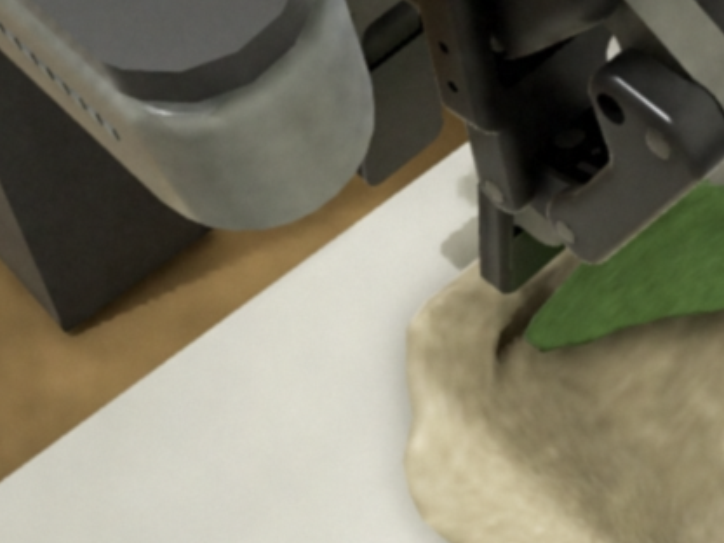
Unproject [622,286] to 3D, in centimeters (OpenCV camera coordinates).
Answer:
(5.5, 0.3, 37.2)

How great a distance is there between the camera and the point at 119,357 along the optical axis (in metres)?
1.215

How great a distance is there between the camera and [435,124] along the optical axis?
0.384 meters

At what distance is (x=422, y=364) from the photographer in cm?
38.7

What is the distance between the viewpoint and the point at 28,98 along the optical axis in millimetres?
1032

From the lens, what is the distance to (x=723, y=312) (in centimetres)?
36.6

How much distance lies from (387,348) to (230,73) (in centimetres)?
22.1

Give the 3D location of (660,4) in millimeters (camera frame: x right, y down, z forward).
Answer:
(45, -41, 270)

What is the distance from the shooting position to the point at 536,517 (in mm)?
358

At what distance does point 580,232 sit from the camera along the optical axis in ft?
1.015

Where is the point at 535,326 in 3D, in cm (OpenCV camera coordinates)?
(3.7, 1.2, 37.6)

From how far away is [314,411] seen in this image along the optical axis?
1.282 feet

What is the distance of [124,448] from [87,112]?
7.68 inches

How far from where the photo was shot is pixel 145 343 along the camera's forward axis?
121.9 cm
